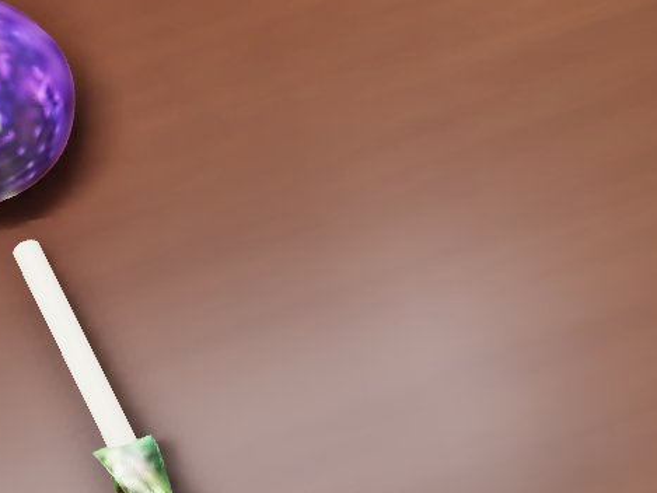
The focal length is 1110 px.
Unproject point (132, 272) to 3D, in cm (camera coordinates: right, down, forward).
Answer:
(-2.6, 0.3, 14.7)

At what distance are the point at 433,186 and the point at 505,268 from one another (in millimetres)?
14

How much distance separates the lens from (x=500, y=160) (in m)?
0.153

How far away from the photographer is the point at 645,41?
0.158 m

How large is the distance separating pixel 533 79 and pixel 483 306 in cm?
3.2

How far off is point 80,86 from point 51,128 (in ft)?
0.070

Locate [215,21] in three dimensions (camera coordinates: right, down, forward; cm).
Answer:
(-1.6, -3.1, 15.5)

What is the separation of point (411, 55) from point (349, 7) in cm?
1.1

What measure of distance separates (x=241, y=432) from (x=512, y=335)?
1.48 inches

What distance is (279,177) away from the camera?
151 millimetres

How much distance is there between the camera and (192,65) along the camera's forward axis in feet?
0.504

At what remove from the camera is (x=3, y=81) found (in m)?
0.126

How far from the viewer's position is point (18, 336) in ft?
0.472

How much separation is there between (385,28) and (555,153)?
2.9 centimetres

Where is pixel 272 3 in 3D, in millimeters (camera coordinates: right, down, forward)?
(-8, -33, 156)

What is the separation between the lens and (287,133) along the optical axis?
15.2 cm

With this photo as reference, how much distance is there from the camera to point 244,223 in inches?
5.86

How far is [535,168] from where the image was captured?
0.501 ft
